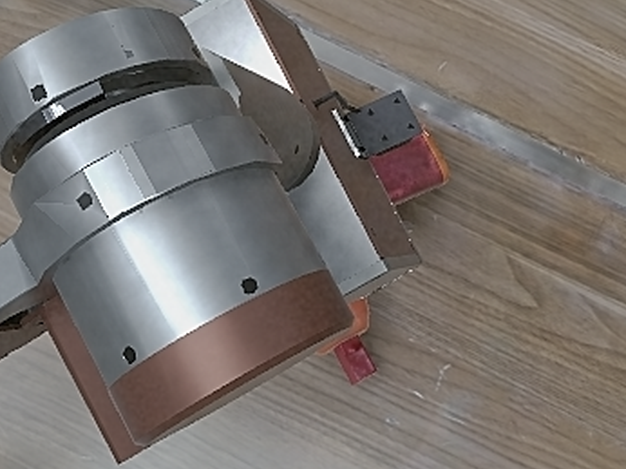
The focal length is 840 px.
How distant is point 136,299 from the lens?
215 mm

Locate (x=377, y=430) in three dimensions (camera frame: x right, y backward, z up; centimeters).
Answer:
(4.3, -56.5, -12.8)

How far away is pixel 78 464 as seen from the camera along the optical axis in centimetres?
57.8

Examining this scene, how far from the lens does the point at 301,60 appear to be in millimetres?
428

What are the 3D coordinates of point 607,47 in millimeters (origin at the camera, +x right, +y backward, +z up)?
(224, -611, 142)

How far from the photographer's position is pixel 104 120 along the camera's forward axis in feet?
0.72

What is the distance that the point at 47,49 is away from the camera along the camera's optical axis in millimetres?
225

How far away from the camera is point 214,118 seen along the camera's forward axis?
226 millimetres

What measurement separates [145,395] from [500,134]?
43.9cm

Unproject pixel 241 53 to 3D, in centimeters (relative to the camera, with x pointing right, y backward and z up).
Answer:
(-3.2, -39.2, 8.4)

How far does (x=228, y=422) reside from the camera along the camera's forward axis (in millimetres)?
575

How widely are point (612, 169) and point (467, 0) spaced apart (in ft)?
0.56

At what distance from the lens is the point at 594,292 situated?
0.57 meters

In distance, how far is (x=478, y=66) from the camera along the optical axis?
61.6 centimetres
